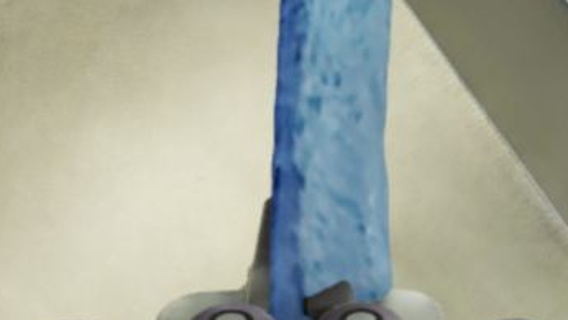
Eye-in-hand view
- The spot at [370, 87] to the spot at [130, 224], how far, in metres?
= 0.247
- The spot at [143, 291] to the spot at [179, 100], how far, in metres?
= 0.072
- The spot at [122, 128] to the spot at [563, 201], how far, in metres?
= 0.164
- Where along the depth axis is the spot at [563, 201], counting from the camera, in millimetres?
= 397
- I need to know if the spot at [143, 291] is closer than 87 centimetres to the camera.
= yep
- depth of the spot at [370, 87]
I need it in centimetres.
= 17.5
